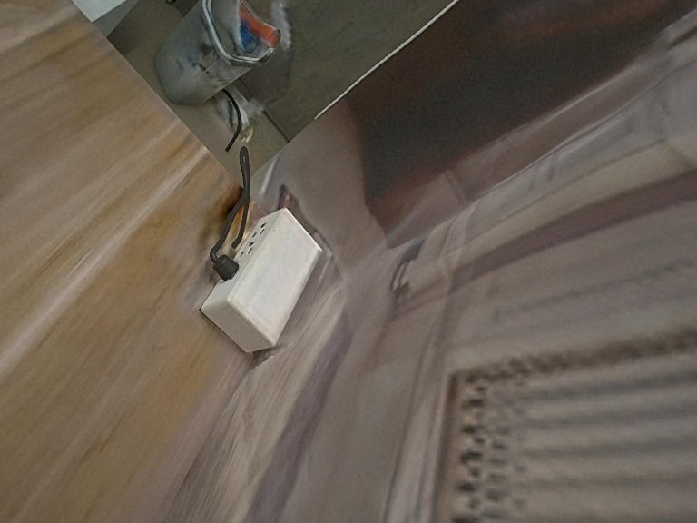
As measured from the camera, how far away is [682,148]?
27.9 cm

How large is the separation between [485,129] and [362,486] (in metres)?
0.418

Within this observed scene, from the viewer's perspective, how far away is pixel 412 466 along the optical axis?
9.53 inches

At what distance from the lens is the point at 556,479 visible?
20.3 centimetres

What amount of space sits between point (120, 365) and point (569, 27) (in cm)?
52.1

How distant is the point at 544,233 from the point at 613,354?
0.095 metres

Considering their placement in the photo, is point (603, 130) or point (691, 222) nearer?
point (691, 222)

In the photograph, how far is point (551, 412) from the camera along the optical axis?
0.223m

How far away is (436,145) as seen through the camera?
0.603m

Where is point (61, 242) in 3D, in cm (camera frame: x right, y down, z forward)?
(-23.3, -1.5, 42.9)

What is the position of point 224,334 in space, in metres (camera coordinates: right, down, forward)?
(-0.122, 0.072, 0.523)

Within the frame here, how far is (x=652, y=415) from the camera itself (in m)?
0.200

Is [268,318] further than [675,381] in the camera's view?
Yes

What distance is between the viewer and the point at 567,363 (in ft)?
0.767

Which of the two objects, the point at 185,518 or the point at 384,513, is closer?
the point at 384,513

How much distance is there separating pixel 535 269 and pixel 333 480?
15.7cm

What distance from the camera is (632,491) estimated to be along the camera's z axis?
0.186 metres
